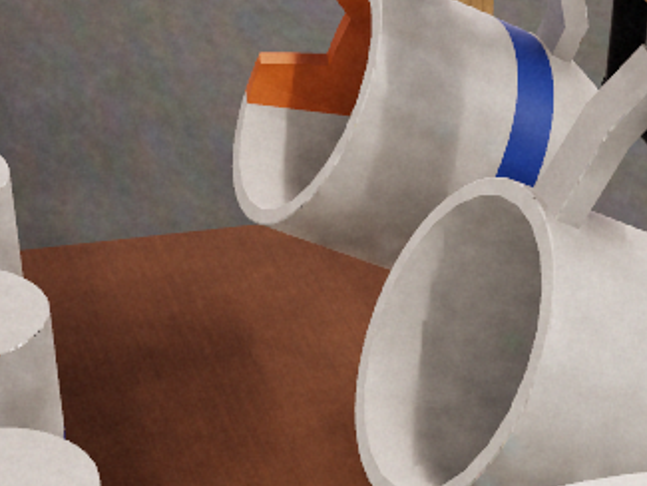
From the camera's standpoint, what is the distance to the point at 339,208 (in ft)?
1.318

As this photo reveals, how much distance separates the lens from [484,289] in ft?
1.196

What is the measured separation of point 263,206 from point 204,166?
325mm

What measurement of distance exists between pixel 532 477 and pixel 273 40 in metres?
0.531

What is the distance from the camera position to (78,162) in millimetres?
744

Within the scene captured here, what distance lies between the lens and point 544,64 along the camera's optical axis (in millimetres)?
417

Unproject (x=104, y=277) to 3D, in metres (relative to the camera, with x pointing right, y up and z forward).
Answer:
(-0.068, -0.011, 0.659)

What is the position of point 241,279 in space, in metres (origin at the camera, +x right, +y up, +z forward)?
(-0.025, -0.012, 0.660)

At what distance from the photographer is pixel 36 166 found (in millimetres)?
741

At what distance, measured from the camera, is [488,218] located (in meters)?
0.352

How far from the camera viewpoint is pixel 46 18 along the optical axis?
33.40 inches

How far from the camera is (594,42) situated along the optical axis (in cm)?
84.4

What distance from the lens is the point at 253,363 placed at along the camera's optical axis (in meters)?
0.619

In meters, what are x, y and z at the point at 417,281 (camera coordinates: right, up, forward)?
(0.016, -0.007, 0.361)
